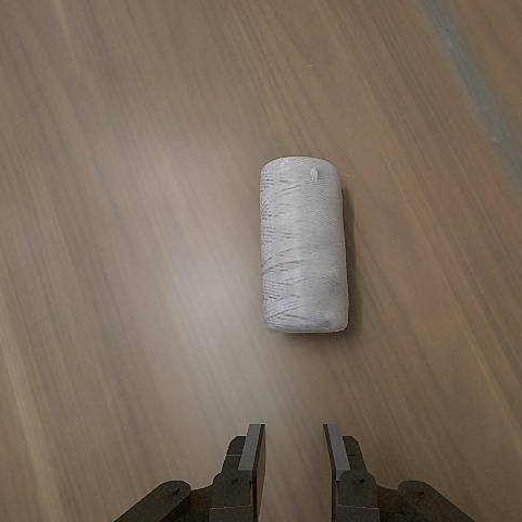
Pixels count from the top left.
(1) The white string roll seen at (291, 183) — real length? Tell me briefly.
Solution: The longest side of the white string roll seen at (291, 183) is approximately 9.8 centimeters.
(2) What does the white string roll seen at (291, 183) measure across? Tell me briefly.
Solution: The width across the white string roll seen at (291, 183) works out to 4.9 centimeters.
